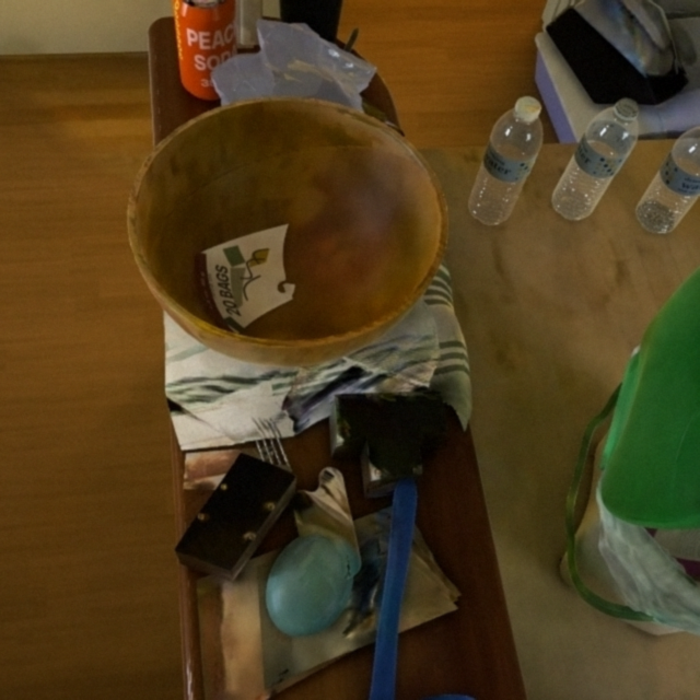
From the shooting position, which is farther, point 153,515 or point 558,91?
point 558,91

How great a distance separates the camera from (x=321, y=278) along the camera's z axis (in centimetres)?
84.9

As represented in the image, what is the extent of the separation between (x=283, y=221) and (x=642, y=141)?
0.631 meters

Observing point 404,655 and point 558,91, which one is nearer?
point 404,655

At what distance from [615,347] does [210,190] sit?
543 mm

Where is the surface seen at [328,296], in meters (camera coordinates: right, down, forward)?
(-0.022, -0.054, 0.837)

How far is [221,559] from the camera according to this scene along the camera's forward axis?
0.673 meters

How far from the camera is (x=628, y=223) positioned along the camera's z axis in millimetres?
1139

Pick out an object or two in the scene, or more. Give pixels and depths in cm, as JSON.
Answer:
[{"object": "large wooden bowl", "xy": [289, 218], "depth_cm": 86.3}, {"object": "brown paper", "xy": [258, 671], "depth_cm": 67.4}, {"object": "clear water bottle", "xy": [504, 158], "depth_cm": 99.2}]

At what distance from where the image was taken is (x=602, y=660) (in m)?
0.865

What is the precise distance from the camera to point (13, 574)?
1704 mm

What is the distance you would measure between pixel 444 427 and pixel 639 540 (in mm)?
188

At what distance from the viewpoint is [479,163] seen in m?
1.163

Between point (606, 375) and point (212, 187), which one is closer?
point (212, 187)

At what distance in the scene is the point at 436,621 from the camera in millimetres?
710

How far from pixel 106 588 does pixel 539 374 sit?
1.109 metres

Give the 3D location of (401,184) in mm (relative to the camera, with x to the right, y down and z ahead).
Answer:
(50, -161, 806)

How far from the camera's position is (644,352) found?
720 millimetres
